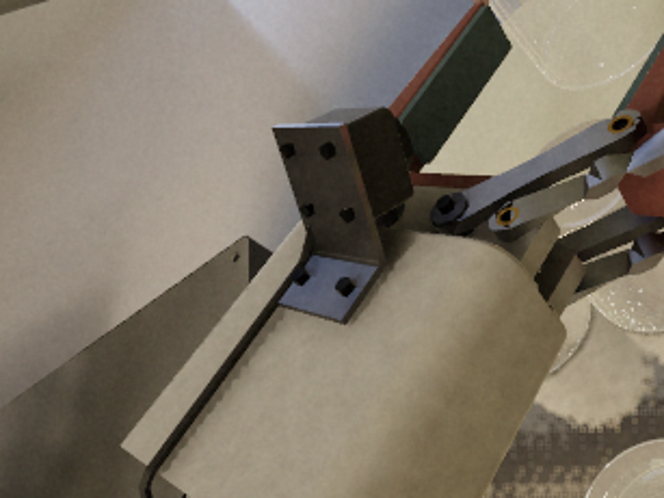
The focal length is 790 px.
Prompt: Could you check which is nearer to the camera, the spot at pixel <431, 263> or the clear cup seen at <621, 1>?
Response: spot at pixel <431, 263>

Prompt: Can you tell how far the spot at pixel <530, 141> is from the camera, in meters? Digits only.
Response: 0.546

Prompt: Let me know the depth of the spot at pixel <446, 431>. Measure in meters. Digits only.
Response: 0.163

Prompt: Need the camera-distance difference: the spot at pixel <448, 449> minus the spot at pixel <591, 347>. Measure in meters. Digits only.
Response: -0.270

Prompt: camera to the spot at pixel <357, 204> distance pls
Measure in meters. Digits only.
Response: 0.183

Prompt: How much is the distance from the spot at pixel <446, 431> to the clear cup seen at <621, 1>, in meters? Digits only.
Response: 0.295

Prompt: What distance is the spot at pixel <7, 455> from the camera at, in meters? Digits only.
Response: 0.892

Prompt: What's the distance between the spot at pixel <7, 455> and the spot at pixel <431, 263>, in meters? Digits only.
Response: 0.840

